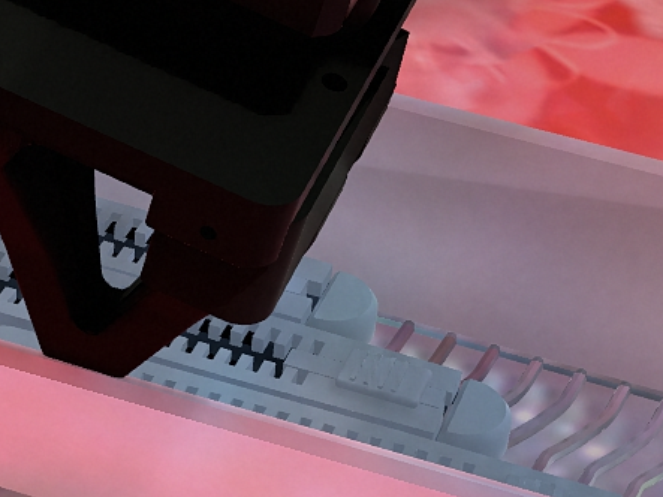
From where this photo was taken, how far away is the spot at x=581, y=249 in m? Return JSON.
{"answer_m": 0.498}
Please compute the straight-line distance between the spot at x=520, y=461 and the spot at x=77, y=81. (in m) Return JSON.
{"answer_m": 0.189}
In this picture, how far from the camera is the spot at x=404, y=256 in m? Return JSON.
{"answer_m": 0.510}
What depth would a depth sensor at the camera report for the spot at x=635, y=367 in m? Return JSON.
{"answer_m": 0.503}
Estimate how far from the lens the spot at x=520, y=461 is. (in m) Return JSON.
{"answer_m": 0.480}
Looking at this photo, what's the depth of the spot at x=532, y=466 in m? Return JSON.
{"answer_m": 0.480}
